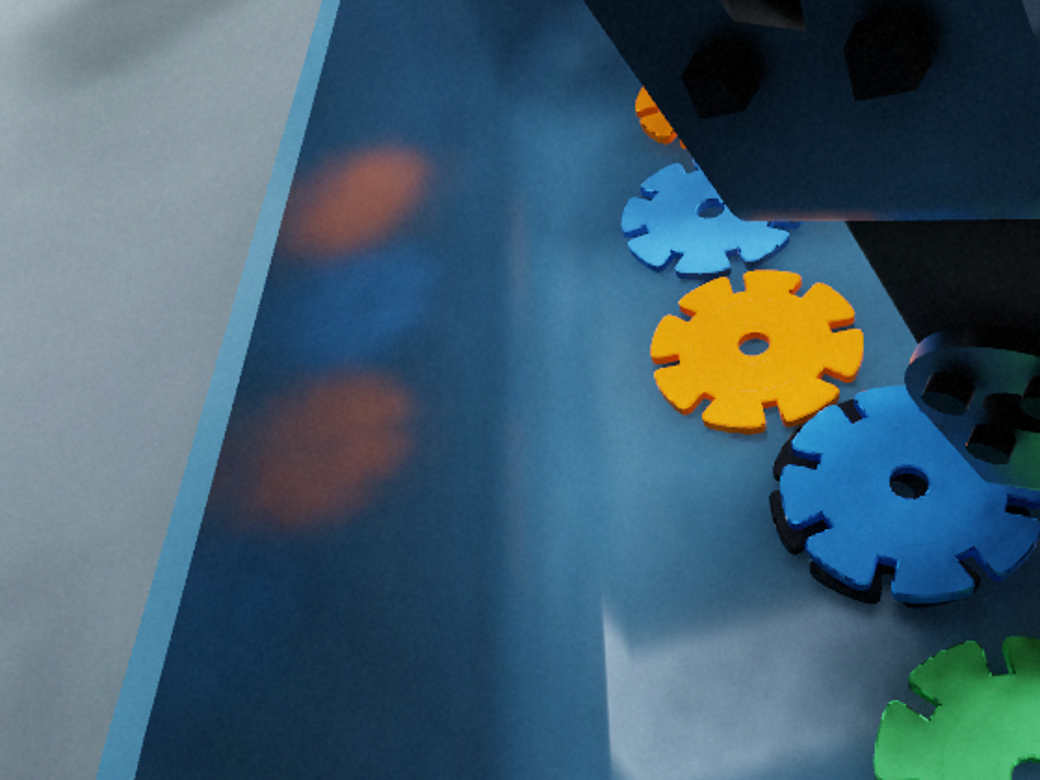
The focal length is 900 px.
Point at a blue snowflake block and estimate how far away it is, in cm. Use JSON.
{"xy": [964, 507], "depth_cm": 11.0}
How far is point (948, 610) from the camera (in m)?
0.11
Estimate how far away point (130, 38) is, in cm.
27.5
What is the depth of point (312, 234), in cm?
8.5
